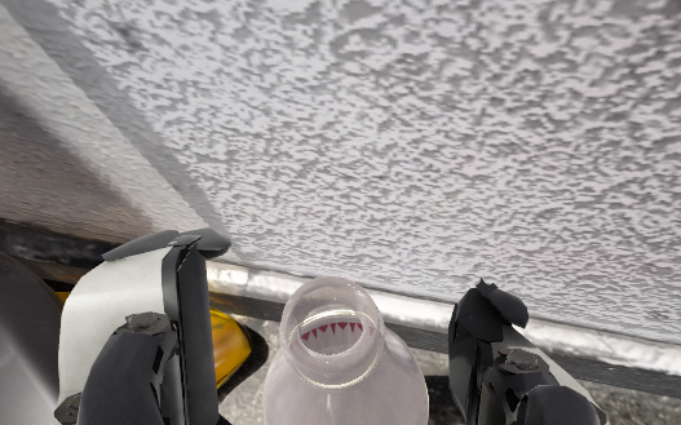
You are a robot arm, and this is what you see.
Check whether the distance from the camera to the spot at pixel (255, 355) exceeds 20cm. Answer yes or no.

yes

